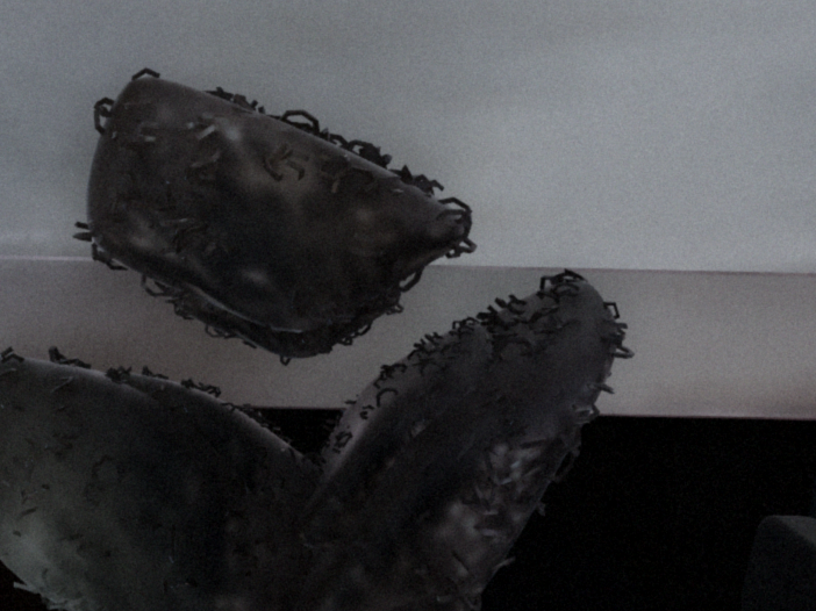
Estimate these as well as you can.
Q: How should I move — left/right, up/down — so the gripper aims at the point at (x=155, y=182)? (Unit: m)
A: left by 0.014 meters; up by 0.025 meters
Q: From where the fingers are now, what move reaches the point at (x=223, y=102)? Give all three directions. (Unit: m)
A: left by 0.006 meters; up by 0.034 meters; forward by 0.046 meters
Q: Depth of the point at (x=539, y=405) from the viewer? (Unit: m)
A: about 0.153 meters
Q: how far is the point at (x=155, y=182) in front of gripper along the direction its pointing
(Unit: m)
A: about 0.044 meters
Q: To grab the point at (x=539, y=405), do I steer left or right?
A: right
